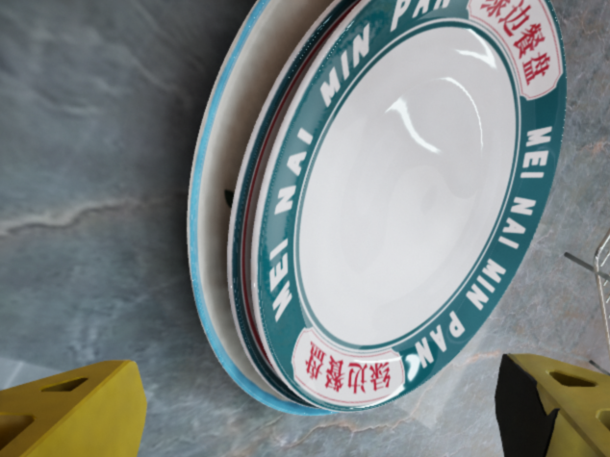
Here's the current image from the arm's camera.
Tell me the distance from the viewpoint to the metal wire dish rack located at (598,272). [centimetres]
Around 38.8 centimetres.
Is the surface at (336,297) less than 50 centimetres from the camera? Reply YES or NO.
YES
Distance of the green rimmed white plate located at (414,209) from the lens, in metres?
It's 0.215 metres away.
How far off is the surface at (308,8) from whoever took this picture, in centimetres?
I'd estimate 15.8 centimetres.
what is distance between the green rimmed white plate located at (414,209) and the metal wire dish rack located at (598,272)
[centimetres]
It comes to 24.8 centimetres.
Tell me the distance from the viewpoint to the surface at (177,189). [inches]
Around 6.5 inches.
